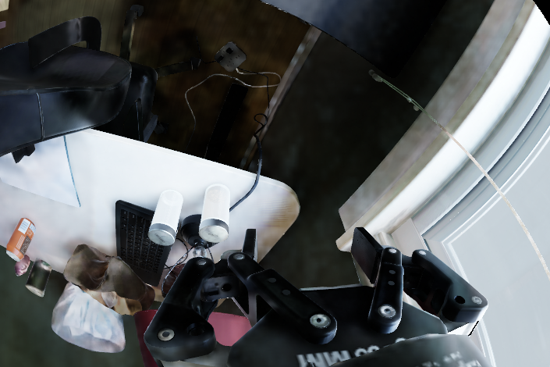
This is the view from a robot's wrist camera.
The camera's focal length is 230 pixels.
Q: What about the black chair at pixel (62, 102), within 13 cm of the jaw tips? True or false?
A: False.
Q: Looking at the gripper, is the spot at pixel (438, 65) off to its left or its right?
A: Right.
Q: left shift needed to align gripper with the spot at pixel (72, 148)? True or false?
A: True.
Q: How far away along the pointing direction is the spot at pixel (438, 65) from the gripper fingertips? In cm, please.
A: 12.8 cm.
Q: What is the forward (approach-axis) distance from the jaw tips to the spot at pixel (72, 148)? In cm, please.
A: 15.2 cm.
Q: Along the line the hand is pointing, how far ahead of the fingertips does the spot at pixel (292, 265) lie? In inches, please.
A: 11.9 in.
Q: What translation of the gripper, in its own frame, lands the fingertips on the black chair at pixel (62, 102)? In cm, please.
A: Left: 24.4 cm / up: 12.6 cm / forward: 3.1 cm.
